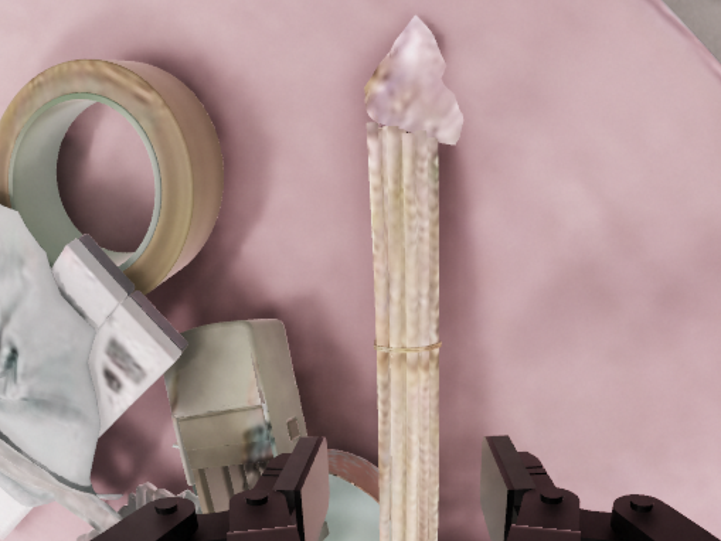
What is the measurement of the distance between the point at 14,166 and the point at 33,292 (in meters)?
0.059

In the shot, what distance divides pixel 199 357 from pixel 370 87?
0.130m

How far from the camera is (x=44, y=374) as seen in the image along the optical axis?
21.6 cm

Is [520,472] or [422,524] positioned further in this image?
[422,524]

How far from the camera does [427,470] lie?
0.221 m

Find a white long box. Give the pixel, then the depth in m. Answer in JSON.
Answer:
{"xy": [121, 323], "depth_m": 0.211}

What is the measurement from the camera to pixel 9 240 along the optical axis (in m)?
0.204

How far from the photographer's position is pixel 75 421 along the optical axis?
23.0 cm

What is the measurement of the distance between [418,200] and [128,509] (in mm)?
227

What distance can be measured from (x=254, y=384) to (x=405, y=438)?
66 mm

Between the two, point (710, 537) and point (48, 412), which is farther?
point (48, 412)

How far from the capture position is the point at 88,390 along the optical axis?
0.225m

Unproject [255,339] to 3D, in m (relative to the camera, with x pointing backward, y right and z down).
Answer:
(-0.222, -0.042, 0.027)

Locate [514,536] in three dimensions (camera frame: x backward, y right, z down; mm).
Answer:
(-80, 25, 42)

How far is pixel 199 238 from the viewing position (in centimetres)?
23.1

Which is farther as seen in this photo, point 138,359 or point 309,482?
point 138,359

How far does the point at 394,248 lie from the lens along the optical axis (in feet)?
0.683

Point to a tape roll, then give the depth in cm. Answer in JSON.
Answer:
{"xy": [176, 108], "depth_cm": 20.4}

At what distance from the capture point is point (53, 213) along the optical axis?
244mm
